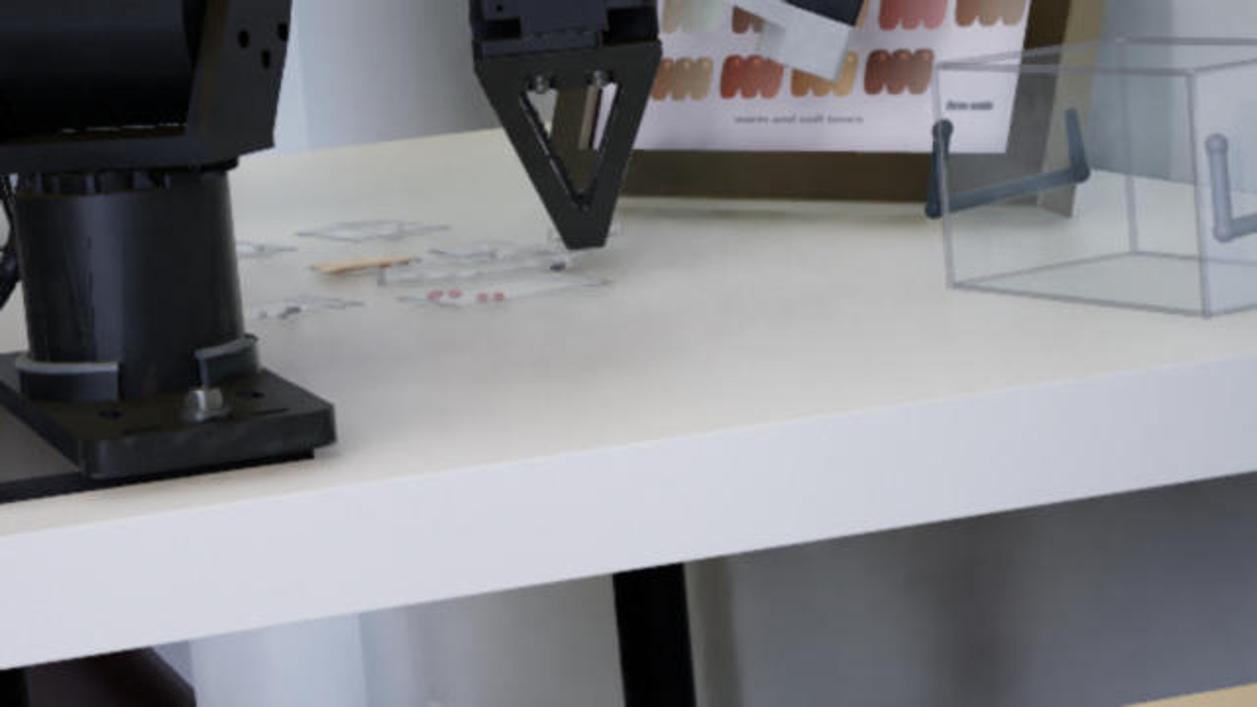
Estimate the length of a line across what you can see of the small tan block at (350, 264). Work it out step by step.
Actual size ≈ 4.7 cm
Edges: (302, 269), (420, 257)
Apparent size = √((420 - 302)² + (269 - 257)²) = 119 px
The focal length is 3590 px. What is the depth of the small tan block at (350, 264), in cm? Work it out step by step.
Distance = focal length × actual size / apparent size = 3590 × 4.7 / 119 = 141.8 cm
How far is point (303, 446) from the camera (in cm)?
96.1
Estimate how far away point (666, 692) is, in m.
1.953
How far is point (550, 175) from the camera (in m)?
1.299
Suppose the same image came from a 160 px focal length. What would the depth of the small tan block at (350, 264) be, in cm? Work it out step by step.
Distance = focal length × actual size / apparent size = 160 × 4.7 / 119 = 6.3 cm
